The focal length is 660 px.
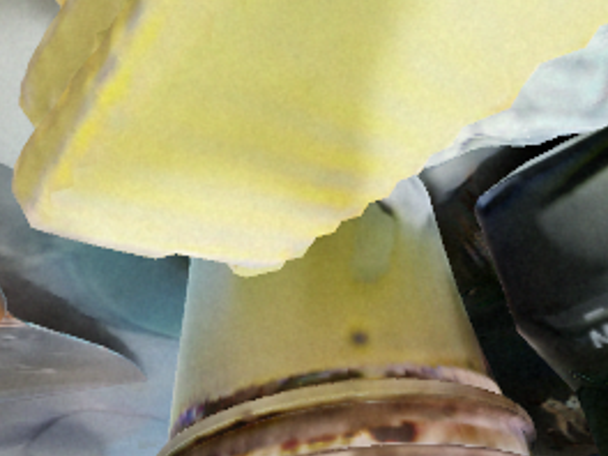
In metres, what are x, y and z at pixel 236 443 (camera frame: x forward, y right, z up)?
(0.180, -0.019, -0.059)

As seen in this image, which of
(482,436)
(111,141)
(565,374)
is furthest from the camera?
(565,374)

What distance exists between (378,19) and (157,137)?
0.041 m

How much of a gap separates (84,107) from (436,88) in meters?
0.061

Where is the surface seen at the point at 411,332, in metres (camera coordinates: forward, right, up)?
(0.195, 0.032, -0.031)

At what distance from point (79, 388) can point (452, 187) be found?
9.02 inches

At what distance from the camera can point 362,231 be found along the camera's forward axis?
21.8 centimetres

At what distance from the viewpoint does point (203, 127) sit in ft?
0.369

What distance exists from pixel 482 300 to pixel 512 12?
0.860 ft

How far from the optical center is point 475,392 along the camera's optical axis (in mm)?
183

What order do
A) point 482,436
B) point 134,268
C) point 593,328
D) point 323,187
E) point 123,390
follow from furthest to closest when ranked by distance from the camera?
1. point 123,390
2. point 134,268
3. point 593,328
4. point 482,436
5. point 323,187

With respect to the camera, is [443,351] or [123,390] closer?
[443,351]

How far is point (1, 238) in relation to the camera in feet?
0.878

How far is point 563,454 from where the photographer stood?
0.577 meters

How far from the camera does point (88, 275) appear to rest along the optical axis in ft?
0.962

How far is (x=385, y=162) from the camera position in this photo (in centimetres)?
13.2

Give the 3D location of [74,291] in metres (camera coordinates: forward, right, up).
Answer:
(0.301, -0.104, -0.029)

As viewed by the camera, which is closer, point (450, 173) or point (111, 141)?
point (111, 141)

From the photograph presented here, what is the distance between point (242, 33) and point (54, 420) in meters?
0.366

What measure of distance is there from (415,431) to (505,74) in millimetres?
96

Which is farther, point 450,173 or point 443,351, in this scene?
point 450,173

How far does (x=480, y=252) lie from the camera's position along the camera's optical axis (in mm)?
317

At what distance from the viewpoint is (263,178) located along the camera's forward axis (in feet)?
0.421
